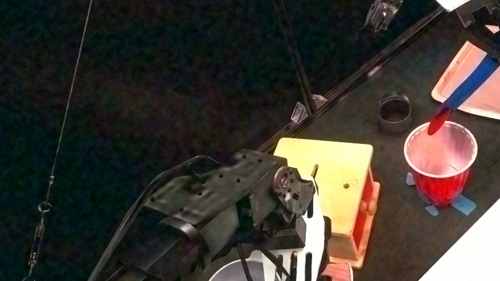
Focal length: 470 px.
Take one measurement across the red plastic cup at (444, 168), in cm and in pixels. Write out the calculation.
True span ≈ 8.0 cm
Endpoints: (410, 169), (470, 168)
Span in pixels = √((470 − 410)² + (169 − 168)²) = 60 px
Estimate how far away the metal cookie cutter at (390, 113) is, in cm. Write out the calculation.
True span ≈ 5.6 cm
Endpoints: (379, 114), (411, 112)
Span in pixels = √((411 − 379)² + (114 − 112)²) = 32 px
Depth = focal length × true span ÷ span in pixels = 470 × 5.6 ÷ 32 = 82.2 cm
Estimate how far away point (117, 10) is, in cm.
58.9
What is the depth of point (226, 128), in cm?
80.7
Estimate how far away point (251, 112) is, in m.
0.82
